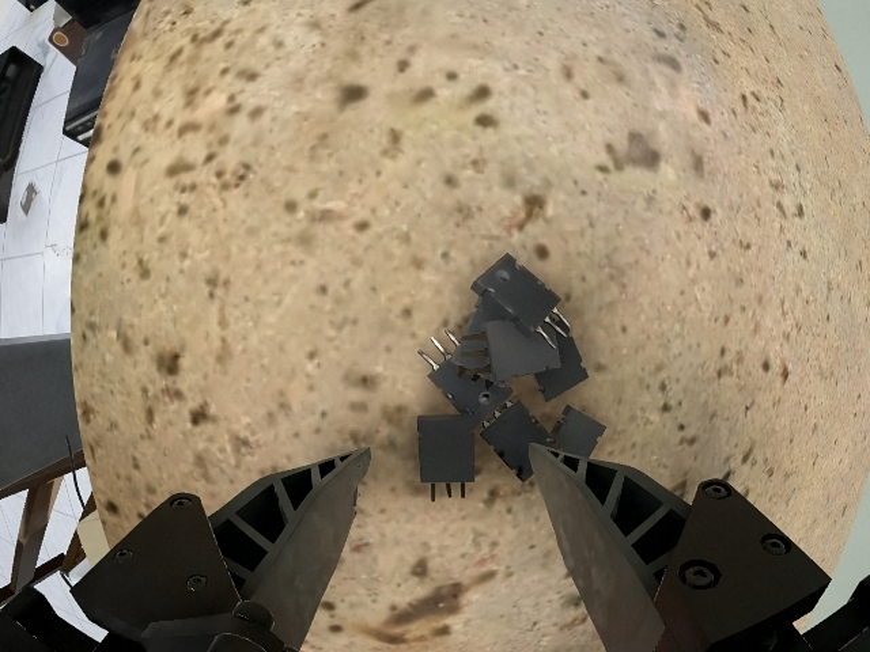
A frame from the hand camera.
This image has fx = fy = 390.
Input: Quick one: in the hand's frame, is the dark grey transistor seen at [457, 463] up or down from the tool line, and how far?
Output: Down 1.1 centimetres.
Input: Project the fingertip-to-dark grey transistor seen at [457, 463] vector onto the approach axis: how long is it?
Output: 1.3 centimetres.
Input: Can you see if point [45, 356] is left of the fingertips?
[A] No
[B] Yes
Output: B
